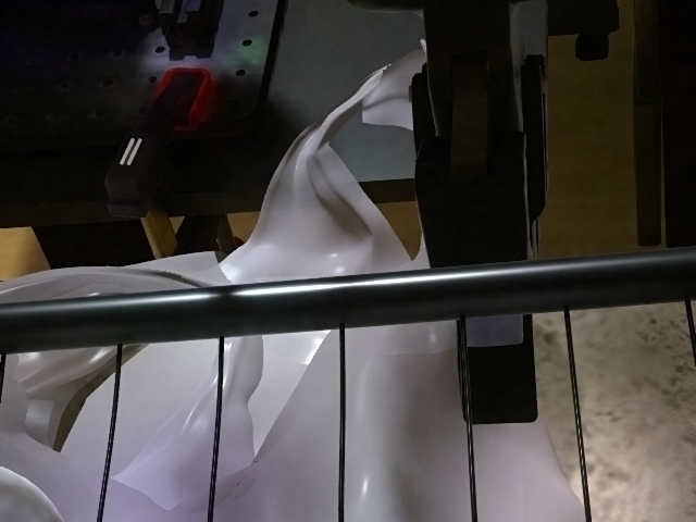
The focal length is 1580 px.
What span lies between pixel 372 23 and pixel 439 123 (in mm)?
489

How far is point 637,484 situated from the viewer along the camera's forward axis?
65.1 cm

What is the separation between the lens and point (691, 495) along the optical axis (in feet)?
2.110

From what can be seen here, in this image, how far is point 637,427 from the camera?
67.0 cm

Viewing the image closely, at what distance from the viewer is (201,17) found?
2.877 ft

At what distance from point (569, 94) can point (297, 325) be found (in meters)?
1.849

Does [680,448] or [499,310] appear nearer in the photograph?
[499,310]

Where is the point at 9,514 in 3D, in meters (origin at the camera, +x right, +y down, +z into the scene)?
(-0.057, 0.042, 0.265)

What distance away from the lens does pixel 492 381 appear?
47.0 cm

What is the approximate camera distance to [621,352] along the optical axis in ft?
2.293

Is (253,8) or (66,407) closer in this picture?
(66,407)

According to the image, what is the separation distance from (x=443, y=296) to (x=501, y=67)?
14.0 cm

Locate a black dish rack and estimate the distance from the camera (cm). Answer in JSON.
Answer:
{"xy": [606, 287], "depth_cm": 28.0}

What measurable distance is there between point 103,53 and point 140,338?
631mm

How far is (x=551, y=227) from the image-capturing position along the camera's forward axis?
1940 millimetres

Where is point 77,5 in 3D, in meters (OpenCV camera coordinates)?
(-0.160, -0.151, 0.938)

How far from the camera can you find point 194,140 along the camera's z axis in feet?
2.810

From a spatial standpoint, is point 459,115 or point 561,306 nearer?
point 561,306
